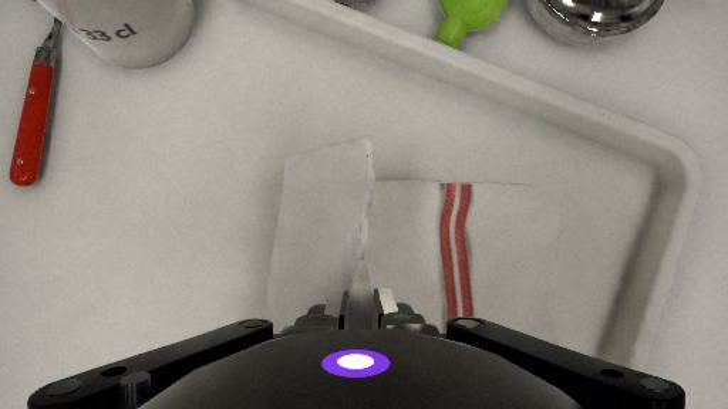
Let me know the depth of the red handled utensil at column 39, row 94.
=> Somewhere near 324 mm.
quick check: the point at column 467, row 179 or the point at column 134, row 379 closer to cam?
=> The point at column 134, row 379.
closest to cam between the point at column 595, row 87 and the point at column 664, row 290?
=> Closer: the point at column 664, row 290
How far does the point at column 508, row 75 lie from the point of view of this shot?
=> Roughly 316 mm from the viewpoint.
is the point at column 552, row 208 behind the point at column 93, row 385 depth-wise
=> Yes
How far does the red handled utensil at column 39, row 94 sit from the point at column 552, row 208?
=> Roughly 366 mm.
From the point at column 93, row 385, how far is the point at column 508, row 75?
=> The distance is about 297 mm.
